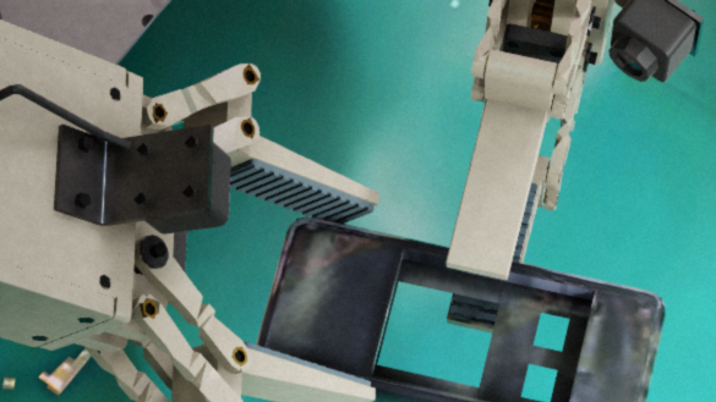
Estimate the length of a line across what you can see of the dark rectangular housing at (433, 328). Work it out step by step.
True size ~ 12.9 cm
Edge pixels: (270, 292), (652, 377)
Size in pixels = sqrt((652 - 270)**2 + (377 - 292)**2) = 391 px
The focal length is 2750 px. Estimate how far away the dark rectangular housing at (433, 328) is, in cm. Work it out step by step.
Distance from the camera = focal length * true size / size in pixels = 2750 * 12.9 / 391 = 90.7 cm
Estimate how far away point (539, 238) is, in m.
1.128
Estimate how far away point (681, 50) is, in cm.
94.7
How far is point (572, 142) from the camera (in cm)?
114.2
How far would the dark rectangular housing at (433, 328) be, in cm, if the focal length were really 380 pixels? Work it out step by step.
Distance from the camera = focal length * true size / size in pixels = 380 * 12.9 / 391 = 12.5 cm
